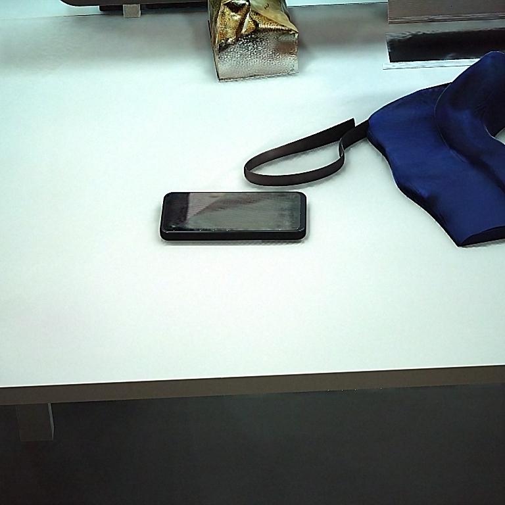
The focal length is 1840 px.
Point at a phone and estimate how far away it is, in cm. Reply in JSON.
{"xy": [246, 210], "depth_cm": 204.5}
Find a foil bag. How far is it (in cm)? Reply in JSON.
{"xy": [250, 24], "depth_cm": 225.0}
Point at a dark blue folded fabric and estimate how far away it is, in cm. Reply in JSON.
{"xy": [446, 150], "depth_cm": 211.3}
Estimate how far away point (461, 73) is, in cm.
217.4
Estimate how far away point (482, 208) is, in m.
2.030
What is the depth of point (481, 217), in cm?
201.7
